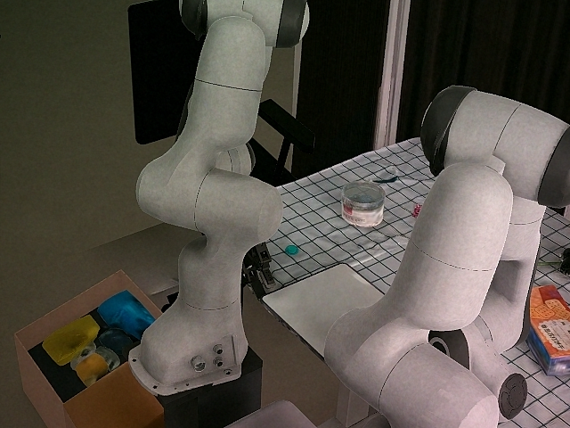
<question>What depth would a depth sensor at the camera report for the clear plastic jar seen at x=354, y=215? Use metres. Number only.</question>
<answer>2.02</answer>
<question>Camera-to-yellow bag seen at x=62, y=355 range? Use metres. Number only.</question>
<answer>2.45</answer>
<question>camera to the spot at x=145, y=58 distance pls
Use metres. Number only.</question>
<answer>2.55</answer>
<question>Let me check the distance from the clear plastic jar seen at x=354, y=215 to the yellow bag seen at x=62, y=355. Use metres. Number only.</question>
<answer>0.96</answer>
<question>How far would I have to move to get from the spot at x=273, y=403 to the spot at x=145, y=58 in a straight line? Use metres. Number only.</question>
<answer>1.32</answer>
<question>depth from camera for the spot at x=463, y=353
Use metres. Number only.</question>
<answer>1.33</answer>
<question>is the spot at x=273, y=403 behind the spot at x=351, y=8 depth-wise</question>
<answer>nope</answer>
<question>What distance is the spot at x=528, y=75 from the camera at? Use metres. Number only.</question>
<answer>2.39</answer>
